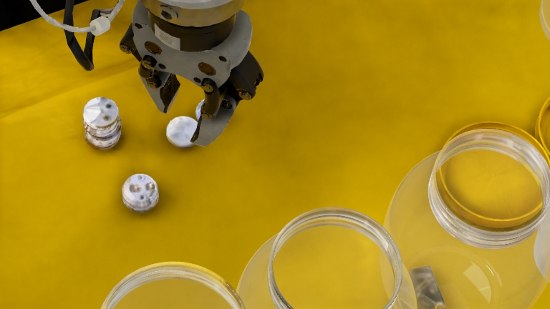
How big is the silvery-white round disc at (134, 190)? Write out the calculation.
Physical span ≈ 2.6 cm
Endpoints: (121, 190), (158, 190)
Span in the image = 158 − 121 = 37 px
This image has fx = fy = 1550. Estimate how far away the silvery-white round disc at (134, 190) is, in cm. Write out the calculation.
Depth = focal length × physical span ÷ span in the image = 1550 × 2.6 ÷ 37 = 108.9 cm
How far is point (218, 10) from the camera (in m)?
0.945
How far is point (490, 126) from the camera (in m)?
1.170
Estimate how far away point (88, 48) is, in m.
0.985
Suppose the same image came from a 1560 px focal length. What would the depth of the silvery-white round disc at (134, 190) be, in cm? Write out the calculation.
Depth = focal length × physical span ÷ span in the image = 1560 × 2.6 ÷ 37 = 109.6 cm
